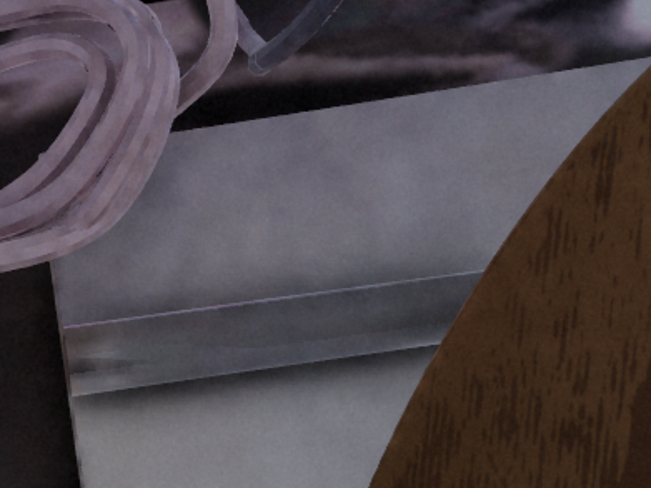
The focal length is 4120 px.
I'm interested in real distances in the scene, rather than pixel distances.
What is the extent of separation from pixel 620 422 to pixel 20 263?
0.524ft

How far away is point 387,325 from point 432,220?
25 millimetres

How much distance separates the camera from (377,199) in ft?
2.036

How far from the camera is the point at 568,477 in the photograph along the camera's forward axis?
0.446 m

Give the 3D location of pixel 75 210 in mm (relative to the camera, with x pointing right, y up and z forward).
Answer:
(-35, 5, 579)

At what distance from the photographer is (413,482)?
18.79 inches

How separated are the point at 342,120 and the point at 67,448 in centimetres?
6.7

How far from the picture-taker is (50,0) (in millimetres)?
590

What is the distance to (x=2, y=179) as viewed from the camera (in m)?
0.633

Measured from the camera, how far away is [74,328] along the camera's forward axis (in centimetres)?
59.6

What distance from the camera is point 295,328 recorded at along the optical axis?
59.8 cm

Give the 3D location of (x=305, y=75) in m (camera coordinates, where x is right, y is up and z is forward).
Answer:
(-0.003, 0.026, 0.648)

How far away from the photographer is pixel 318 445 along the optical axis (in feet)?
1.962

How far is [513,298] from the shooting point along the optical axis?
458mm

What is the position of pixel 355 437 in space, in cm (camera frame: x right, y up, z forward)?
(0.4, -2.8, 59.9)

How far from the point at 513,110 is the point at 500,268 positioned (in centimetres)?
16.9
